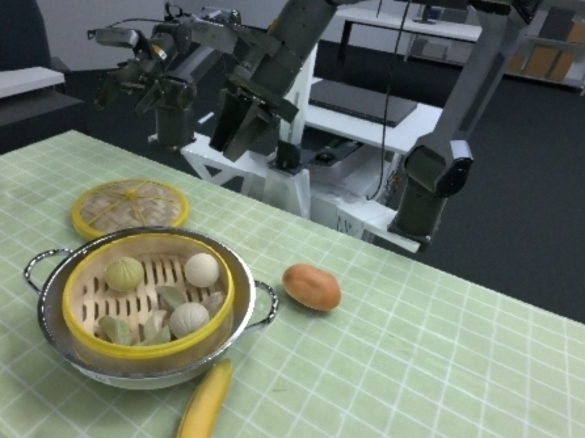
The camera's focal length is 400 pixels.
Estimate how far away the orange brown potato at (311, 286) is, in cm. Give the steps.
Actual span ≈ 9.1 cm
Edges: (283, 275), (340, 298)
Apparent span = √((340 - 283)² + (298 - 275)²) = 61 px
Depth = focal length × actual span / apparent span = 400 × 9.1 / 61 = 59.7 cm
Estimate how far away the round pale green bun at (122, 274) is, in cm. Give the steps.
Actual span ≈ 5.2 cm
Edges: (104, 274), (143, 274)
Apparent span = 143 - 104 = 39 px
Depth = focal length × actual span / apparent span = 400 × 5.2 / 39 = 53.3 cm
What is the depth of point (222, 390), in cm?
45.9
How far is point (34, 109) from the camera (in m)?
1.379
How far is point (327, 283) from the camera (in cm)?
58.6
